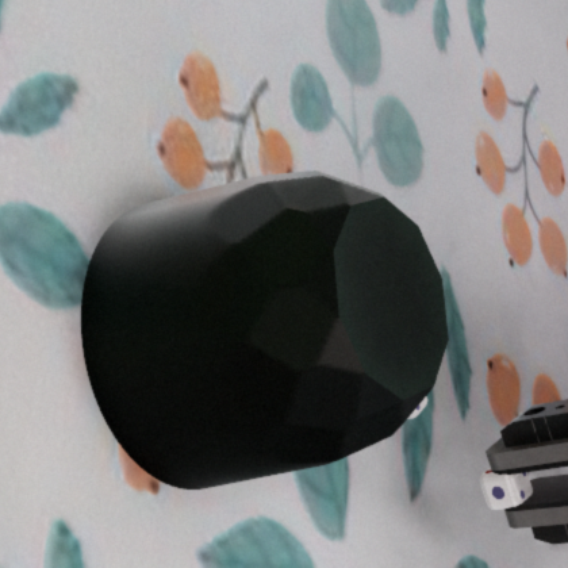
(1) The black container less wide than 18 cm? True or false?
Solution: true
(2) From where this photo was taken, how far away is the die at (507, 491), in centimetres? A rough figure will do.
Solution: roughly 44 cm
